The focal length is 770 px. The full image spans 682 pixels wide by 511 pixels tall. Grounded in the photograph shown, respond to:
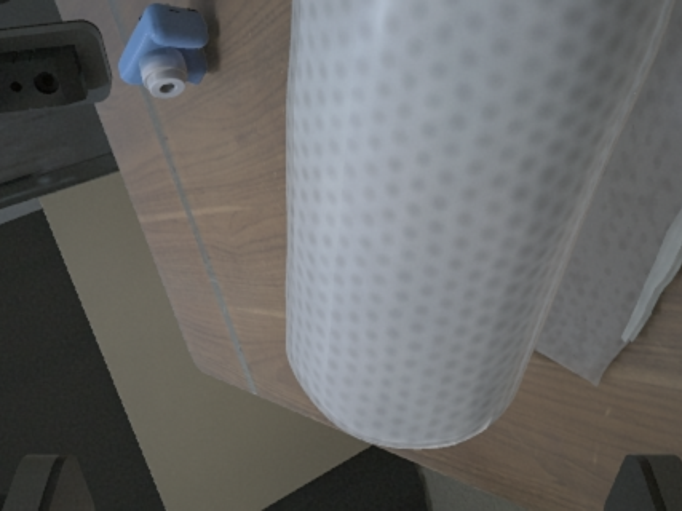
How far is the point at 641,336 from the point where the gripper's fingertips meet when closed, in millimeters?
255

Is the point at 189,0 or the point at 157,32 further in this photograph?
the point at 189,0

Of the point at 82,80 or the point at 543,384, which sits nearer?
the point at 82,80

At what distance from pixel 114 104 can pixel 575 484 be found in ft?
2.302

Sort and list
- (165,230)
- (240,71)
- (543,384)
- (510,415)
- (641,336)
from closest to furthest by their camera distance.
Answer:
1. (641,336)
2. (543,384)
3. (510,415)
4. (240,71)
5. (165,230)

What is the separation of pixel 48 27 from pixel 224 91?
43.1 cm

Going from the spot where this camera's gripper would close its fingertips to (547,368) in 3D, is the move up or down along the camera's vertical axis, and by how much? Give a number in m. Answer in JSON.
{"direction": "down", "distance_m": 0.027}

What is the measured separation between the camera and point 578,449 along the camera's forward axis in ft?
1.356

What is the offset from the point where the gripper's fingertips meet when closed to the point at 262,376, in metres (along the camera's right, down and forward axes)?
(-0.086, 0.097, 0.693)

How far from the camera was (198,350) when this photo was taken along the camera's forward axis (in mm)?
1006

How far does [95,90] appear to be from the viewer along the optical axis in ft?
0.707

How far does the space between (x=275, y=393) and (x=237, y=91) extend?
34.0 centimetres

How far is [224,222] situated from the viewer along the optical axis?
0.745 meters

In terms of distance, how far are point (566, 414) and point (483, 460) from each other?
0.349ft

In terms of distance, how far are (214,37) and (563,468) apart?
408 millimetres

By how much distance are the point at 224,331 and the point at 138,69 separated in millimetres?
358

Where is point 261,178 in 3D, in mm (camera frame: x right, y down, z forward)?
(-66, -64, 632)

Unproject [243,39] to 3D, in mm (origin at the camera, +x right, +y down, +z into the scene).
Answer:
(-72, -160, 566)

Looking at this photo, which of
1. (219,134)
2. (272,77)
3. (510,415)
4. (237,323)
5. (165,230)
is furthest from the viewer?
(165,230)

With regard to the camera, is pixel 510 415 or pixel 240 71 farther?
pixel 240 71

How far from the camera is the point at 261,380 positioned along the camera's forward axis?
83.2cm

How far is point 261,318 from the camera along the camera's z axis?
75.8 cm

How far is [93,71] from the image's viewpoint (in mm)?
212

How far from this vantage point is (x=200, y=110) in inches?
27.15

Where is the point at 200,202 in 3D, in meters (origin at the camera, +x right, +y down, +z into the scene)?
(-0.144, -0.055, 0.782)

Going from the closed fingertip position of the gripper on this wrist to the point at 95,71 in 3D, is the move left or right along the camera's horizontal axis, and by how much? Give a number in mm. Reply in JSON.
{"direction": "left", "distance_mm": 70}

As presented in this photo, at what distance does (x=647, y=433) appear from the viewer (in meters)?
0.365
